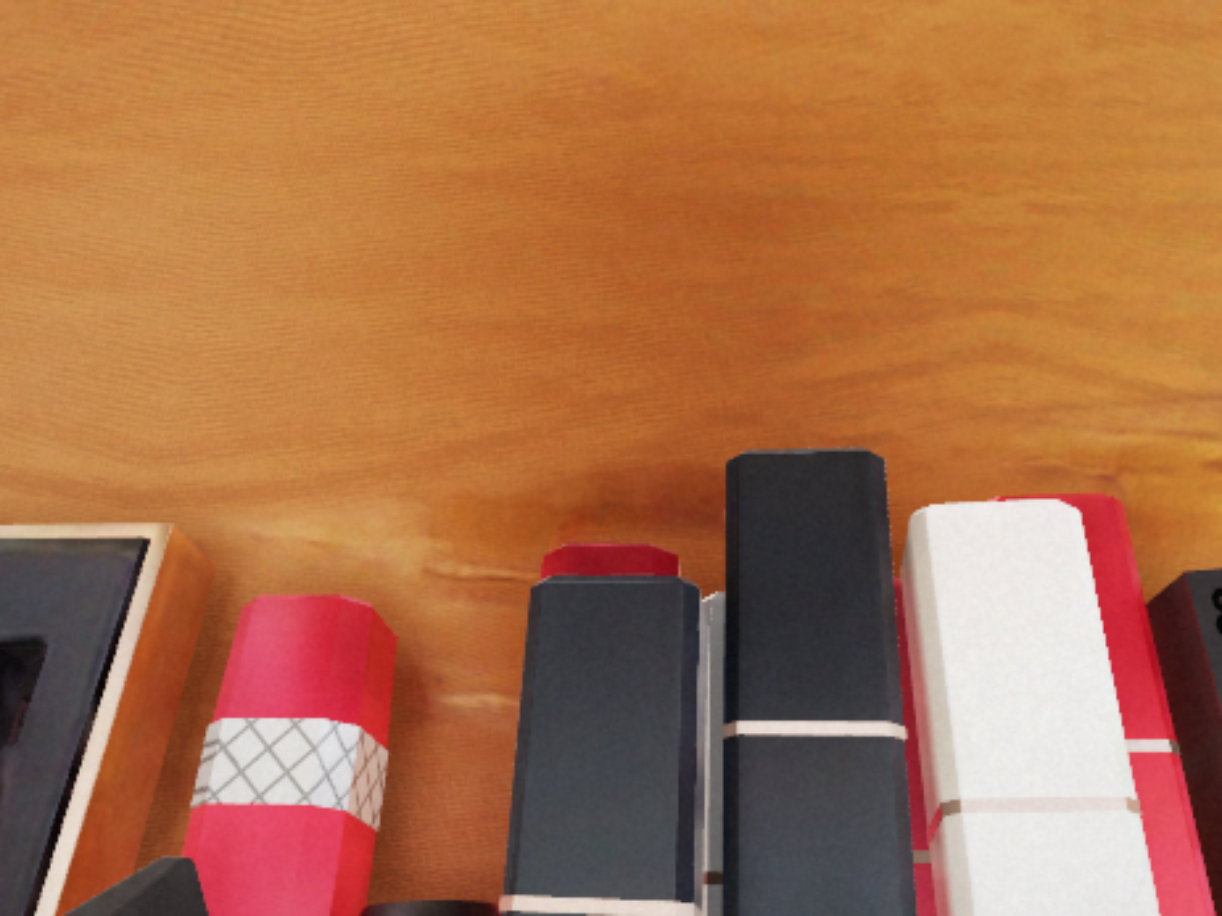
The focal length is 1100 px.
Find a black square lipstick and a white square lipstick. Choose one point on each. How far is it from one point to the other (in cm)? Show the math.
Black square lipstick: pixel (837, 774), depth ≈ 12.1 cm
White square lipstick: pixel (1020, 756), depth ≈ 12.1 cm
Gap across the image ≈ 2.0 cm
Depth gap = 12.1 − 12.1 = 0.0 cm
Total distance = √(gap across the image² + depth gap²) = √(2.0² + 0.0²) = 2.0 cm
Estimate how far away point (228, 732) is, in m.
0.15
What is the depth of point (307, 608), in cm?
15.8
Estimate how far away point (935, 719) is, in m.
0.12
